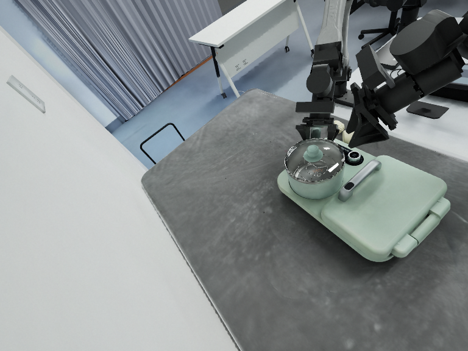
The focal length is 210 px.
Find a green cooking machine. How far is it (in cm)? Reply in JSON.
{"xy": [382, 197], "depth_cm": 52.0}
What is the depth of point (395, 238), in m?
0.46
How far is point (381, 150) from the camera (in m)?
0.70
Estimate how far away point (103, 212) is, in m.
0.44
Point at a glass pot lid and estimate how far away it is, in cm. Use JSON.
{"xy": [309, 160], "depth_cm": 56.9}
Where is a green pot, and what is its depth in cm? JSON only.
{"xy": [329, 188], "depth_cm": 57.1}
